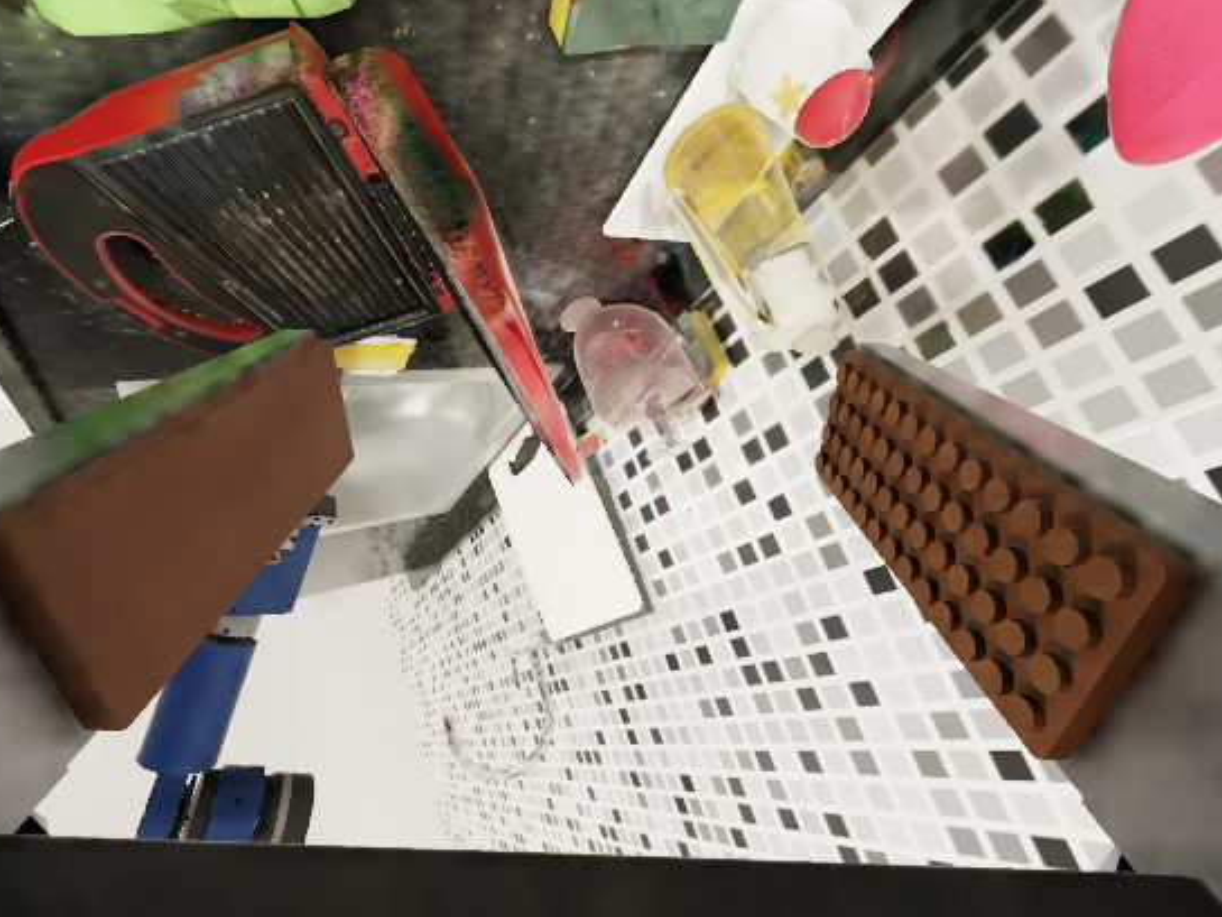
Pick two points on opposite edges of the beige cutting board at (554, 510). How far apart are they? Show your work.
Real size ≈ 32.8 cm
Edges: (524, 428), (598, 625)
Size in pixels = √((598 − 524)² + (625 − 428)²) = 210 px
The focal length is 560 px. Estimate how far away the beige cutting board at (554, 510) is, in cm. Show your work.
Distance = focal length × real size / size in pixels = 560 × 32.8 / 210 = 87.5 cm
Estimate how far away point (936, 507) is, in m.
0.059
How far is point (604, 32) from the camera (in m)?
0.314
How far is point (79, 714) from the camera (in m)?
0.045
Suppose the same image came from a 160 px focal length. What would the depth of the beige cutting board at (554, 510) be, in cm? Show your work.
Distance = focal length × real size / size in pixels = 160 × 32.8 / 210 = 25.0 cm
